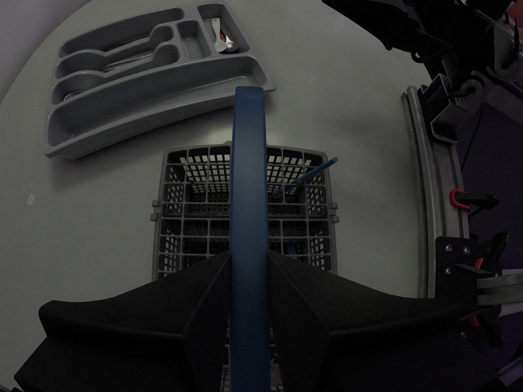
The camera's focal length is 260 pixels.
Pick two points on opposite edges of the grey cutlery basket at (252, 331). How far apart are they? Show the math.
Real size ≈ 14.8 cm
Edge pixels: (153, 239), (335, 239)
Apparent size = 335 - 153 = 182 px
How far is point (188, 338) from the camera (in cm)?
3.7
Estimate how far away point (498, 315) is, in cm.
26.1
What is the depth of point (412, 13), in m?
0.173
